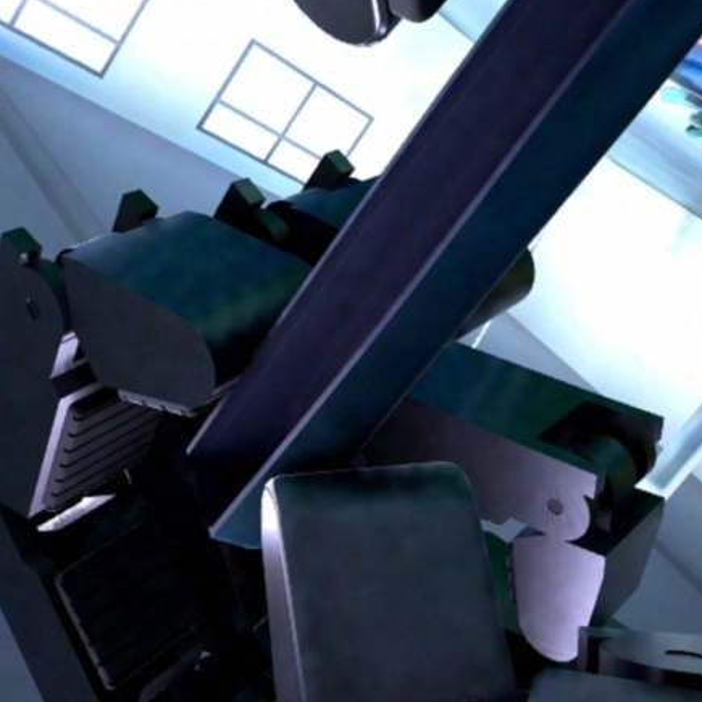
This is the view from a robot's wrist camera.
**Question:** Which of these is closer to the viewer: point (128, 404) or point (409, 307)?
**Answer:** point (409, 307)

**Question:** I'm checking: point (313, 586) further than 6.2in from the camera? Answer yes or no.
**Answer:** no

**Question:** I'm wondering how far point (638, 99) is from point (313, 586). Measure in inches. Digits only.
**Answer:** 2.3

